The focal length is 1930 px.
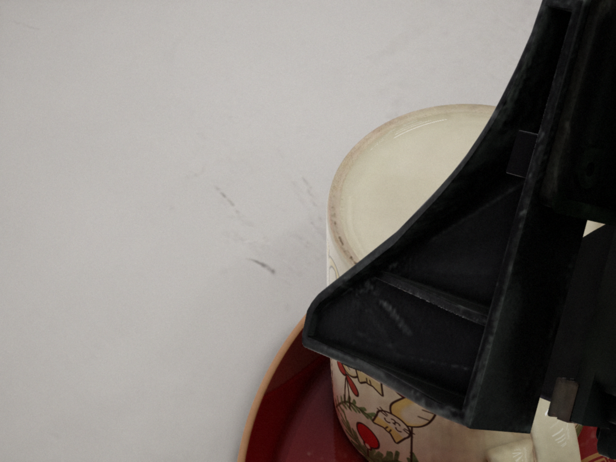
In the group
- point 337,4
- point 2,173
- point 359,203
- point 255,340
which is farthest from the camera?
point 337,4

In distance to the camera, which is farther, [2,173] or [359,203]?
[2,173]

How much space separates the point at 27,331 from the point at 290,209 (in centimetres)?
12.7

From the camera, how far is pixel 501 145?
44.6 cm

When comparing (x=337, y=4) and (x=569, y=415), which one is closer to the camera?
(x=569, y=415)

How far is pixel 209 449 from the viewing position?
75.9cm

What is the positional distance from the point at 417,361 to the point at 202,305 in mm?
344

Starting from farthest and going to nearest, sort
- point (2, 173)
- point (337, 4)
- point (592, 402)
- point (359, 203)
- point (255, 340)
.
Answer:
point (337, 4) > point (2, 173) > point (255, 340) > point (359, 203) > point (592, 402)

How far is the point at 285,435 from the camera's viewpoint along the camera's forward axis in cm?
75.8

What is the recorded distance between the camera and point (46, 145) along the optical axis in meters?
0.869

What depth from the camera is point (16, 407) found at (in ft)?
2.545

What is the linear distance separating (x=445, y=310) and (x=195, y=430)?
31.6 centimetres

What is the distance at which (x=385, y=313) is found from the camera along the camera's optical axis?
480 millimetres

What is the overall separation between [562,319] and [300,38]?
42.0 centimetres

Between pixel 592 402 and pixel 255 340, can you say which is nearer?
pixel 592 402

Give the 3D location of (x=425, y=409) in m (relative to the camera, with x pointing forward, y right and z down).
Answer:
(0.696, 0.042, 0.065)

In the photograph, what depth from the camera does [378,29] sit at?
2.987 ft

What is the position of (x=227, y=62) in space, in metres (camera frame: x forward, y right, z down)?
(0.899, -0.037, -0.078)

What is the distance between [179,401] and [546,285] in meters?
0.361

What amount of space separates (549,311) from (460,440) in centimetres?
27.5

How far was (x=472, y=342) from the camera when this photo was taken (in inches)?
18.01

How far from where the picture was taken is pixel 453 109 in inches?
28.19

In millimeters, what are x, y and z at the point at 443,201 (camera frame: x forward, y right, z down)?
(459, 32, -7)
